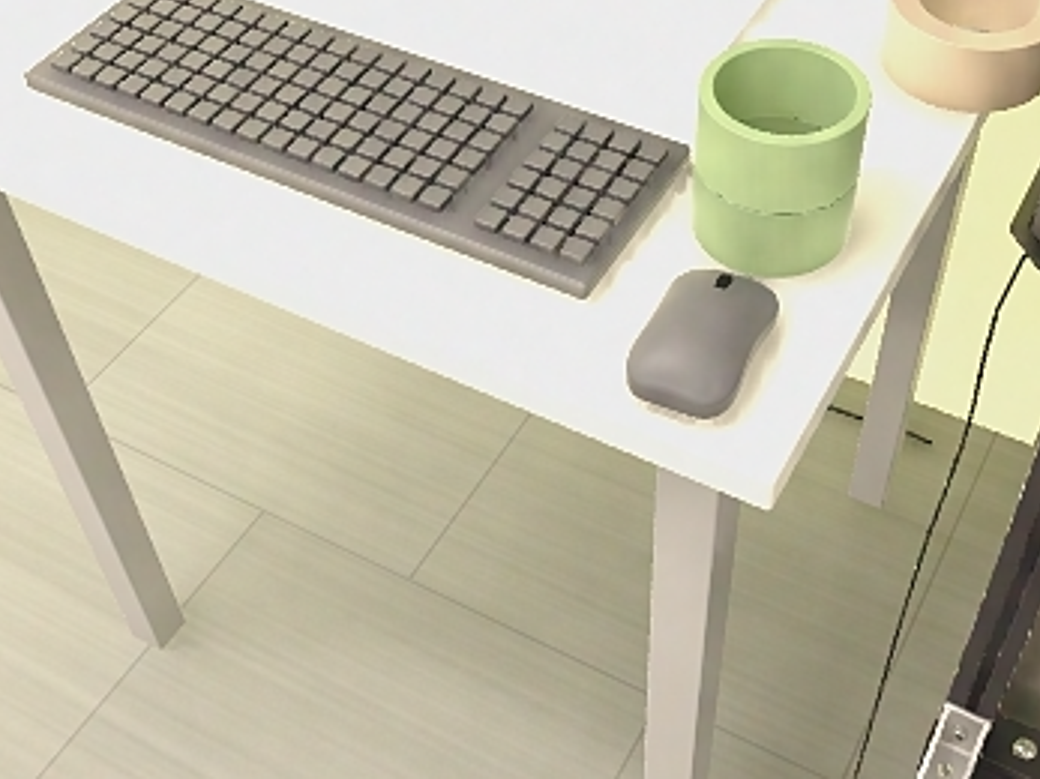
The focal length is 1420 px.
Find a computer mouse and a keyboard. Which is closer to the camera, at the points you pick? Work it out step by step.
Computer mouse: at (729, 328), depth ≈ 74.1 cm
Keyboard: at (558, 163), depth ≈ 85.0 cm
Compare the depths: 74.1 < 85.0
Closer: computer mouse
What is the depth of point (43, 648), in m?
1.48
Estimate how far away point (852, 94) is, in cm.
78.0
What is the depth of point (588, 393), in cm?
75.6
